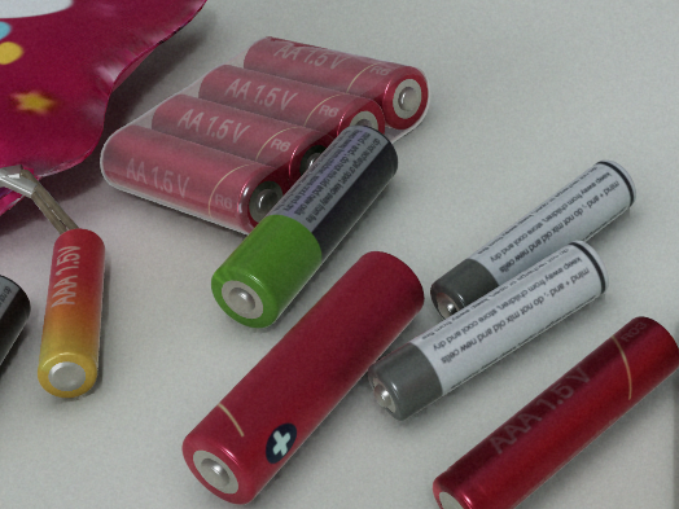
Operator: What width must the gripper clear to close on the white battery at 544,289 (metres)? Roughly is fine.
Robot: Roughly 0.01 m.
Operator: Please report the distance between the lens and the white battery at 544,289. (Unit: metres) Roughly is fine.
Robot: Roughly 0.22 m.
Operator: Okay, and how long is the white battery at 544,289 (metres)? Roughly is fine.
Robot: Roughly 0.04 m.
